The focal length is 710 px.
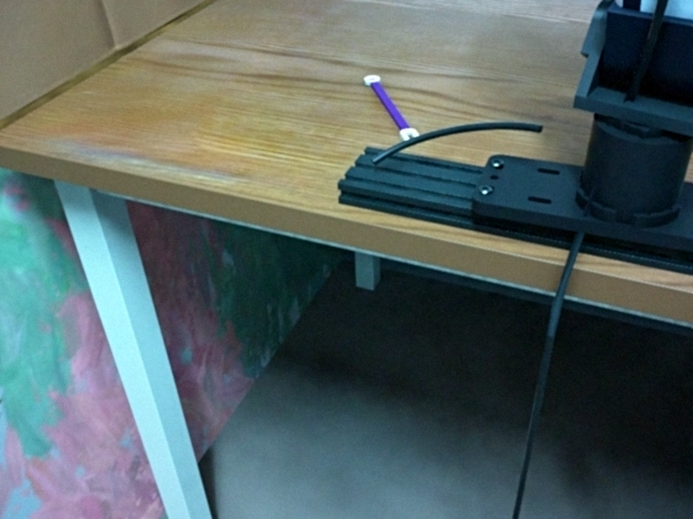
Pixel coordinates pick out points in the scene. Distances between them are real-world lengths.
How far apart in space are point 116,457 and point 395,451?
493 mm

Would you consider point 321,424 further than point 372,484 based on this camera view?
Yes

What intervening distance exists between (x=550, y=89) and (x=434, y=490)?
0.772 m

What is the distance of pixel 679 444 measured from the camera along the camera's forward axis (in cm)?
127.7

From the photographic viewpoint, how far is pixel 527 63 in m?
0.747

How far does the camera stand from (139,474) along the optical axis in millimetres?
1113

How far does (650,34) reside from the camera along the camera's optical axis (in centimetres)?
39.8

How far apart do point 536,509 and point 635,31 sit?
96.4cm

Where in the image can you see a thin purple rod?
[373, 80]

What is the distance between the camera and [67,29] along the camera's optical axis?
2.404 feet

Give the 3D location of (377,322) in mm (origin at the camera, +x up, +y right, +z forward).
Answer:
(-138, 68, 1562)

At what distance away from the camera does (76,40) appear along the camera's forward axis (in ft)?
2.449

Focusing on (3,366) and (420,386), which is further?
(420,386)

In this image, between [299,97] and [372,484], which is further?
[372,484]

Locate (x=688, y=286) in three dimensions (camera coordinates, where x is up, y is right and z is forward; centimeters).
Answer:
(-1.7, 21.9, 45.7)

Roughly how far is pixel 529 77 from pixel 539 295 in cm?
93.1

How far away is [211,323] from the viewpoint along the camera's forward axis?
4.010ft

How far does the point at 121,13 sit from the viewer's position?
801 millimetres
